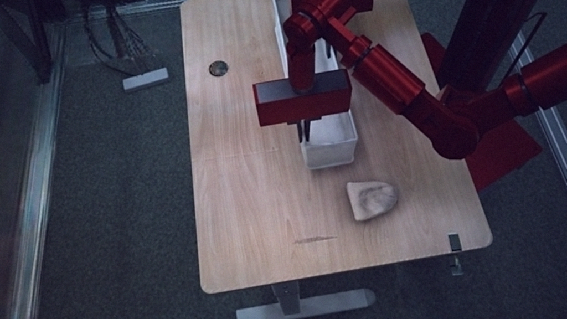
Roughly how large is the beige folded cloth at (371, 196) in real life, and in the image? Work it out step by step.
Real span ≈ 10.2 cm
Edges: (350, 203), (396, 189)
Span in the image = √((396 − 350)² + (203 − 189)²) = 48 px
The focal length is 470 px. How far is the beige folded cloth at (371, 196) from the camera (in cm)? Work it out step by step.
Distance = focal length × real span / span in the image = 470 × 10.2 / 48 = 99.9 cm
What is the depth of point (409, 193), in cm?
100.7
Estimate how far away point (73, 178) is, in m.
1.796
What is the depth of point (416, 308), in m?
1.519
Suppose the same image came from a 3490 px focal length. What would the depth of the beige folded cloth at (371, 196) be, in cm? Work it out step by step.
Distance = focal length × real span / span in the image = 3490 × 10.2 / 48 = 741.6 cm
